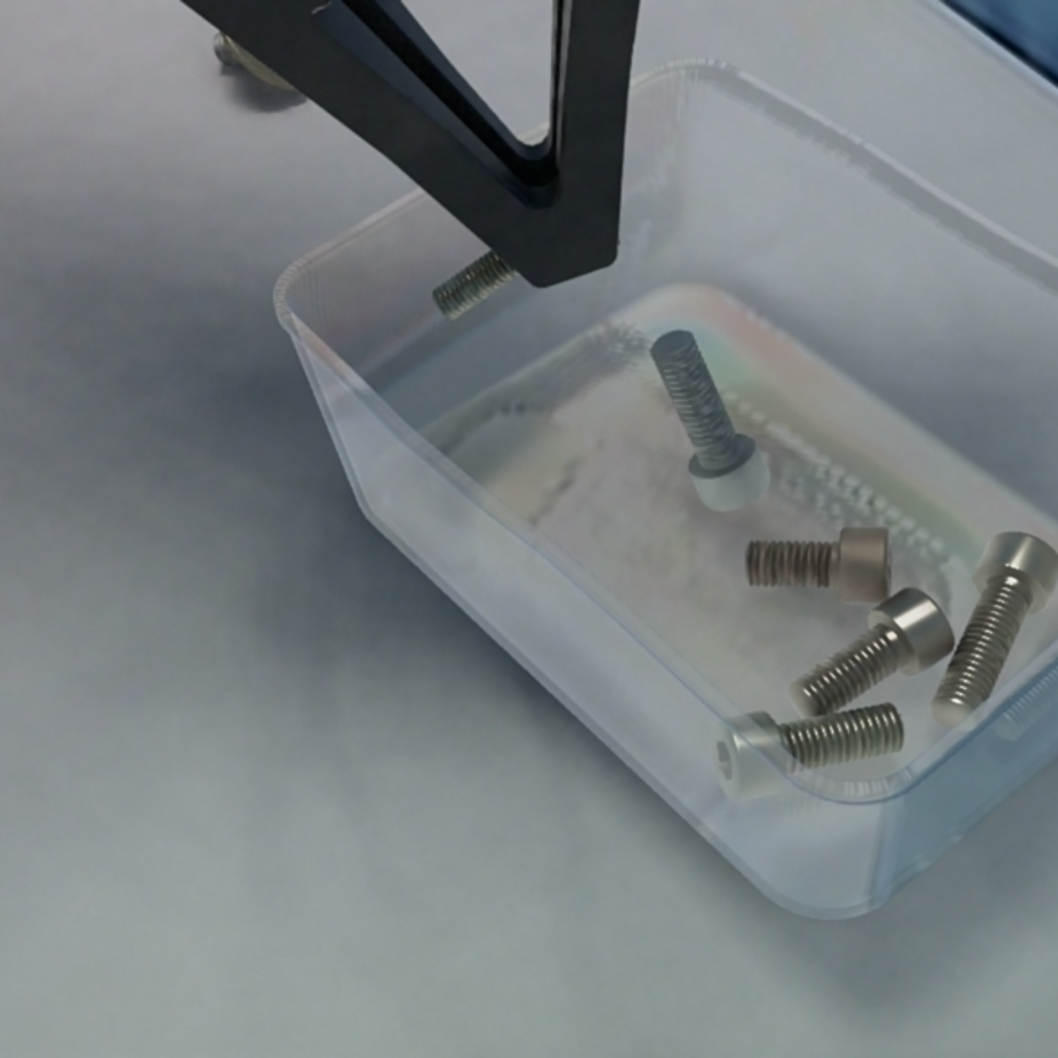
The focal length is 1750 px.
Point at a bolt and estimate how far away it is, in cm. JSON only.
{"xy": [845, 559], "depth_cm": 29.0}
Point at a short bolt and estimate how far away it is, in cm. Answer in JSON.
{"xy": [902, 619], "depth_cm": 28.0}
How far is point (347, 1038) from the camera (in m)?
0.254
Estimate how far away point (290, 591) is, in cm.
31.1
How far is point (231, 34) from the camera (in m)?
0.234
